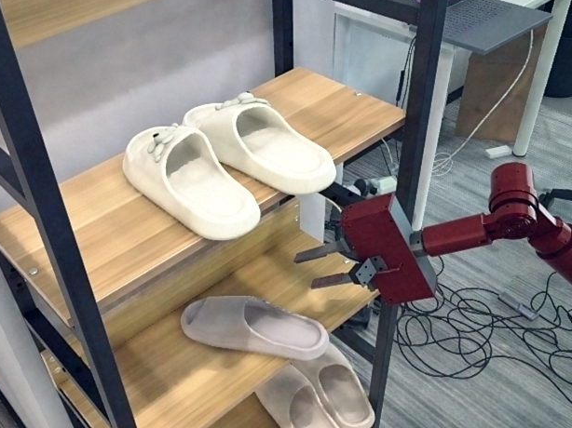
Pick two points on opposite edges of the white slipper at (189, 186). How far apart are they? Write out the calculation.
Real span ≈ 10.1 cm
Opposite edges: (169, 213), (215, 154)
Apparent span = √((215 − 169)² + (213 − 154)²) = 75 px
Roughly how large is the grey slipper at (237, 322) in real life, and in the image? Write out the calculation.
Real span ≈ 26.7 cm
Opposite edges: (182, 313), (328, 337)
Apparent span = √((328 − 182)² + (337 − 313)²) = 148 px
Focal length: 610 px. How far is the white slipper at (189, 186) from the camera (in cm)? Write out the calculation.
Distance = focal length × real span / apparent span = 610 × 10.1 / 75 = 82.1 cm
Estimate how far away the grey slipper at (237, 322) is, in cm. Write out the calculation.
Distance = focal length × real span / apparent span = 610 × 26.7 / 148 = 110.0 cm
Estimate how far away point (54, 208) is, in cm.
54.8
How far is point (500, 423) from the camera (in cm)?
168.3
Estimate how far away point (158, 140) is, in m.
0.782
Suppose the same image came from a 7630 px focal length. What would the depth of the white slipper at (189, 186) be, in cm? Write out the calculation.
Distance = focal length × real span / apparent span = 7630 × 10.1 / 75 = 1027.5 cm
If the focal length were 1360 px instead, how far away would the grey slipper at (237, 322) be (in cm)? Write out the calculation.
Distance = focal length × real span / apparent span = 1360 × 26.7 / 148 = 245.4 cm
